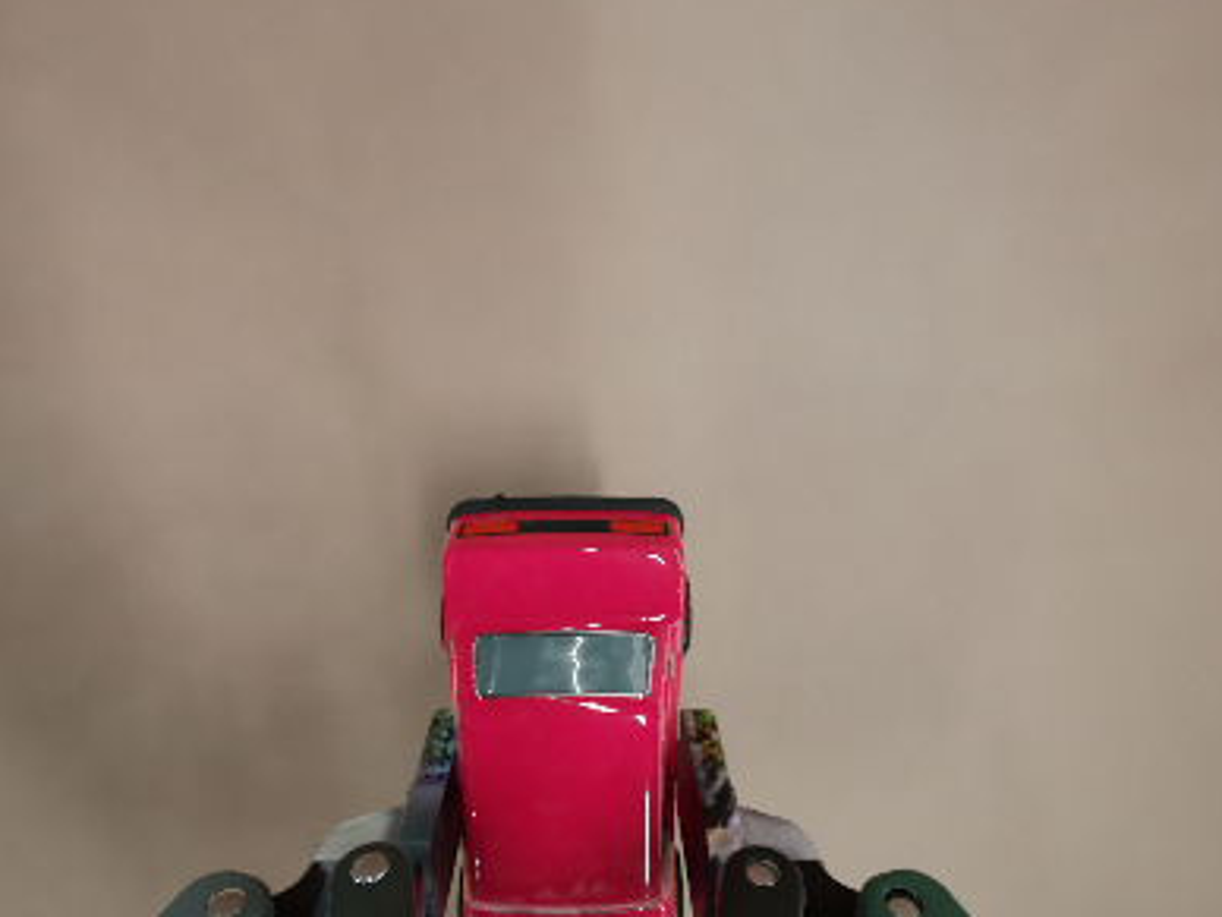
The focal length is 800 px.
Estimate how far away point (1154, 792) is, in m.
0.24
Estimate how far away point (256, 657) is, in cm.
23.2
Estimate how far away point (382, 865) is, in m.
0.12
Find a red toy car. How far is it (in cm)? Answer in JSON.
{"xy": [581, 650], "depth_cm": 13.8}
